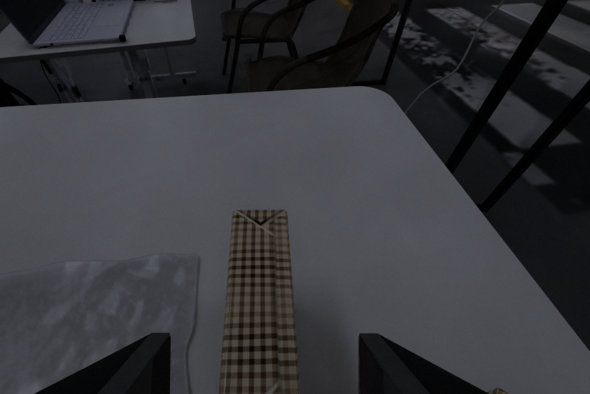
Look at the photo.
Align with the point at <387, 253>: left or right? right
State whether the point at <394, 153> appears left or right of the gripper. right
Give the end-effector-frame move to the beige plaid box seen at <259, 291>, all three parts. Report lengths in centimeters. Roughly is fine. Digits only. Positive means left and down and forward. (0, -2, 3)
